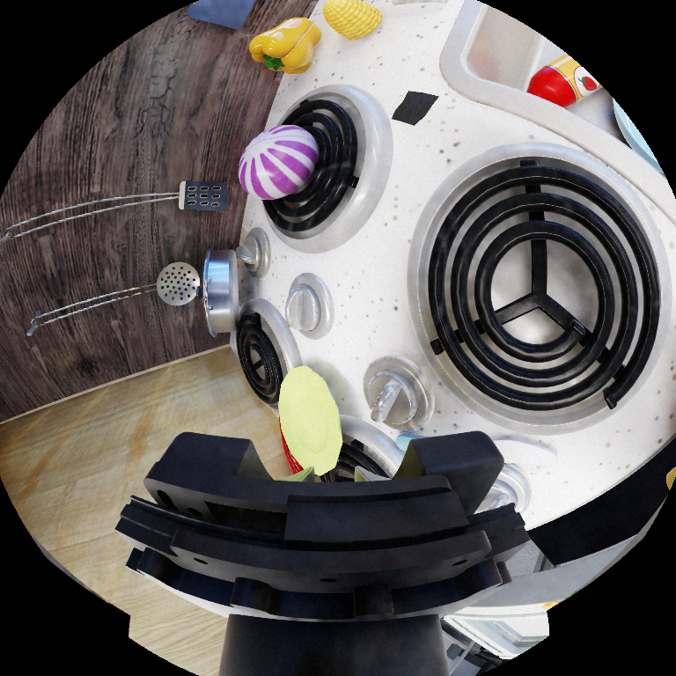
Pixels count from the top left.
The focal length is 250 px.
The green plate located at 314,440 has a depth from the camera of 0.210 m.
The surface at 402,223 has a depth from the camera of 0.126 m.
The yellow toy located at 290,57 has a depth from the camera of 0.103 m.
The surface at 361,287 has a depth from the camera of 0.160 m.
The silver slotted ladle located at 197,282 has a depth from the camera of 0.241 m.
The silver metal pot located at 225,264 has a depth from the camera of 0.210 m.
